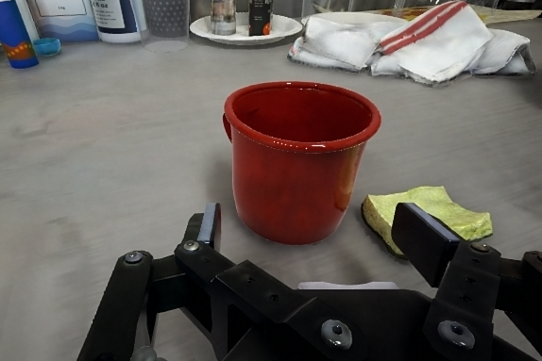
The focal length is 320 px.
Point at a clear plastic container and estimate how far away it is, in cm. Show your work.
Pixel: (160, 28)
Endpoints: (133, 11), (188, 11)
Size in the image = 188 - 133 = 55 px
Physical size ≈ 9.1 cm
Distance from the camera = focal length · physical size / size in the image = 320 · 9.1 / 55 = 52.9 cm
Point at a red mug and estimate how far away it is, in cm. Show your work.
Pixel: (274, 126)
Endpoints: (302, 82), (302, 244)
Size in the image = 244 - 82 = 162 px
Physical size ≈ 11.2 cm
Distance from the camera = focal length · physical size / size in the image = 320 · 11.2 / 162 = 22.1 cm
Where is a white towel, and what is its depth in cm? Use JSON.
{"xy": [324, 42], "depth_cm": 47.9}
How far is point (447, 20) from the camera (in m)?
0.456
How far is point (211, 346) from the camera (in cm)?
15.7
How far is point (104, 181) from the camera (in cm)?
26.4
